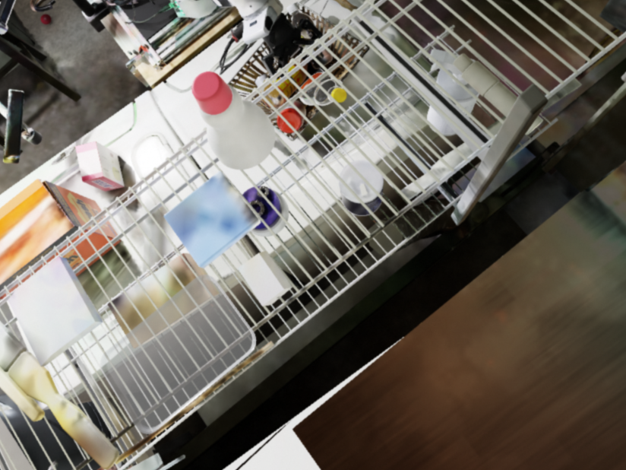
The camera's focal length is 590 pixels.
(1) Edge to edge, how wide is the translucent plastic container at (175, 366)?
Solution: Around 5.3 inches
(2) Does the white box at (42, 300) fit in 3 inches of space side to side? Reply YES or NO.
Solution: NO
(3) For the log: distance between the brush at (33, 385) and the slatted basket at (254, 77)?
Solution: Around 41.2 inches
